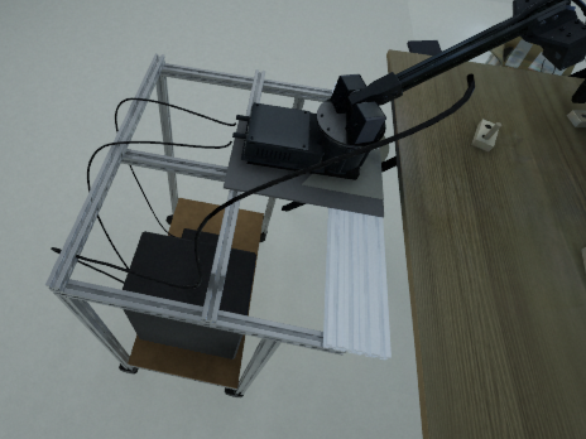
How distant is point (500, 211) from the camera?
2.186ft

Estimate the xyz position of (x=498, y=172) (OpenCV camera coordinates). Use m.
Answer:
(0.328, -0.085, 0.709)

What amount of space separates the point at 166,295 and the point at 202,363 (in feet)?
1.042

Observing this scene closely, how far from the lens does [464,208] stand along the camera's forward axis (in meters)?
0.655

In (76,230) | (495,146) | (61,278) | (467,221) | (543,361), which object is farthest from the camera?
(495,146)

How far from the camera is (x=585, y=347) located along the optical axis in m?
0.578

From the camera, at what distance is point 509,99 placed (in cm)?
81.8

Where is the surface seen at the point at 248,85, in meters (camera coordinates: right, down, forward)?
(-0.097, -0.277, 0.754)

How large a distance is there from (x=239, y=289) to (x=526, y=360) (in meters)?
0.444

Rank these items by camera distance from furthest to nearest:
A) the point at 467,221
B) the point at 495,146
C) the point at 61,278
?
1. the point at 495,146
2. the point at 467,221
3. the point at 61,278

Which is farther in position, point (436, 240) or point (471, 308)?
point (436, 240)

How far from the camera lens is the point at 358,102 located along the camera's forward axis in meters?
0.541

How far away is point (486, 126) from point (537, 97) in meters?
0.171

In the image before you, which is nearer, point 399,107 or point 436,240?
point 436,240

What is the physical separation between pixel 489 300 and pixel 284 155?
0.336m

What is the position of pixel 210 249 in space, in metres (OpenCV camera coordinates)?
(-0.181, 0.060, 0.794)

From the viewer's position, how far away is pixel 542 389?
0.538 meters

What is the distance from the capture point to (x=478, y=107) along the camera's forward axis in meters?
0.788

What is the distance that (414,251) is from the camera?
597 mm

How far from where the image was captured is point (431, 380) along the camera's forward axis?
1.679 ft

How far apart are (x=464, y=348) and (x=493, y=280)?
0.115 meters

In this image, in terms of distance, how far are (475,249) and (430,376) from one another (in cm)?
20.5

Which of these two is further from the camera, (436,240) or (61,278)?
(436,240)
